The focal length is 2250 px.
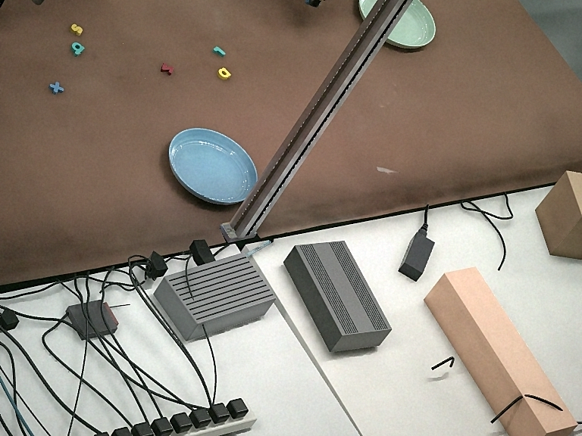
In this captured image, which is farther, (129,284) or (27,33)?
(27,33)

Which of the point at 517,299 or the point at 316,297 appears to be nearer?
the point at 316,297

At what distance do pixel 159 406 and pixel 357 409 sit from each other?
0.433m

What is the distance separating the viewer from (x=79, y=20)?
4.741m

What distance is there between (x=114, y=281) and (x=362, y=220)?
682 mm

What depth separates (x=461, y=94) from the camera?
5.161m

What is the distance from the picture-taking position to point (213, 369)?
427.9 centimetres

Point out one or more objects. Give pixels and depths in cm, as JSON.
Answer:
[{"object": "blue plate", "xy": [217, 169], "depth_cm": 462.5}, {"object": "dark grey power supply", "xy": [339, 317], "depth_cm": 442.7}]

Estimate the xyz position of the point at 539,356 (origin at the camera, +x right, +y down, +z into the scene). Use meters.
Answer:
(0.520, 0.290, 4.713)

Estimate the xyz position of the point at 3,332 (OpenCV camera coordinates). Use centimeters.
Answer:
(-52.4, 20.9, 409.5)

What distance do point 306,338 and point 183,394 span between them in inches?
13.53

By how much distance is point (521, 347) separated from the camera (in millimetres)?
4562

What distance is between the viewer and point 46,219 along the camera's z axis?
4329 millimetres

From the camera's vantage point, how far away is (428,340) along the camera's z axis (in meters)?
4.595

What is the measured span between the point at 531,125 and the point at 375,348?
36.52 inches

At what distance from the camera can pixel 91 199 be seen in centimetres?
441.8

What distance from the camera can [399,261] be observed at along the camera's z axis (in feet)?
15.452
